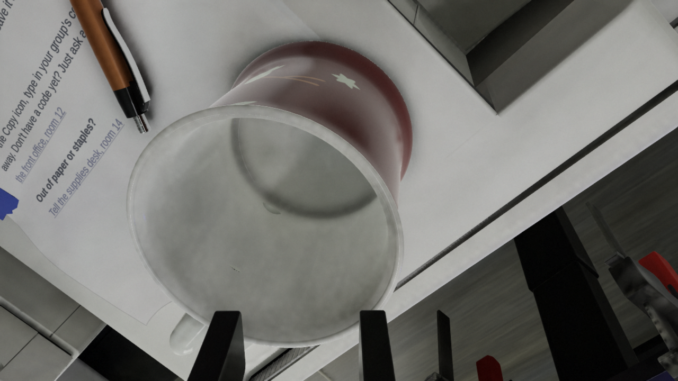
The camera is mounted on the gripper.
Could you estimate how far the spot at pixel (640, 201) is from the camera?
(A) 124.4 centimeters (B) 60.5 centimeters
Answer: A
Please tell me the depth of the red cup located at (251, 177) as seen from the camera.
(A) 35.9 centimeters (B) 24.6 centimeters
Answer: B
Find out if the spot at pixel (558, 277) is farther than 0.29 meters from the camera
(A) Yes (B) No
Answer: A
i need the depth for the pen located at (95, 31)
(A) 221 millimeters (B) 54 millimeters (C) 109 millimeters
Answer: A
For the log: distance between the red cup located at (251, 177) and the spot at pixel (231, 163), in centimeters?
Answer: 1.5 centimeters
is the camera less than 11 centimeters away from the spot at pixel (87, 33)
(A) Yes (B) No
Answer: B
